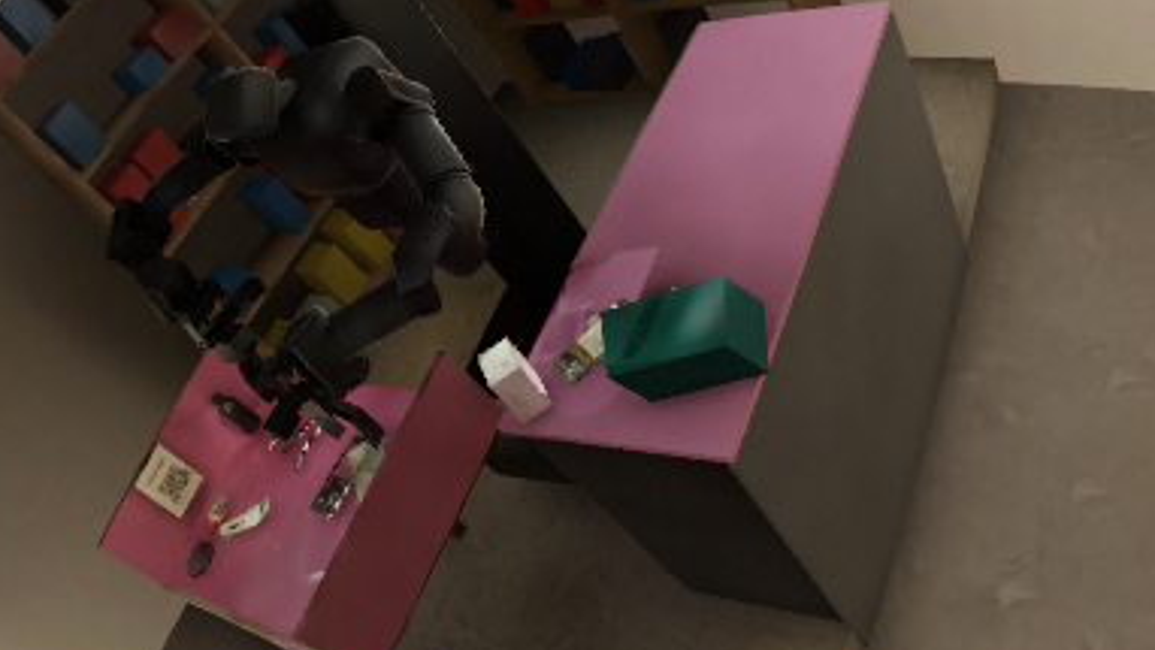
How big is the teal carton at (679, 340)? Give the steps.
Actual size ~ 24.6 cm
Opposite edges: (605, 359), (764, 319)
Apparent size = sqrt((764 - 605)**2 + (359 - 319)**2) = 164 px
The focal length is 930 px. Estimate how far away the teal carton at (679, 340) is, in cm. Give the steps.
Distance = focal length * actual size / apparent size = 930 * 24.6 / 164 = 139.5 cm
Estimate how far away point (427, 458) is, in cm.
140.6
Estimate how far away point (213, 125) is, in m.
1.415
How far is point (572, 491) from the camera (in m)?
2.386
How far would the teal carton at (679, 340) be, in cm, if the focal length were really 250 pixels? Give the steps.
Distance = focal length * actual size / apparent size = 250 * 24.6 / 164 = 37.5 cm
